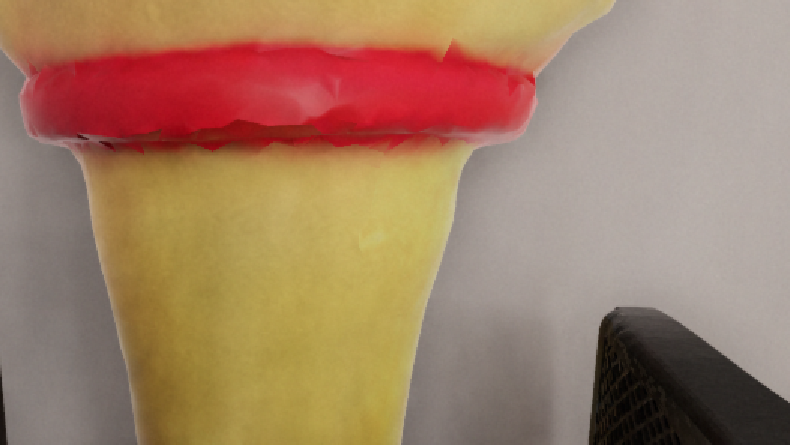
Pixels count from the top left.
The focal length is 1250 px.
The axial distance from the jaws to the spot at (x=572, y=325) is 2.4 centimetres.
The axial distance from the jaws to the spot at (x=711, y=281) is 2.1 centimetres.
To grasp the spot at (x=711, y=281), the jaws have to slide right.
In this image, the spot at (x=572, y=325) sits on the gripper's right.
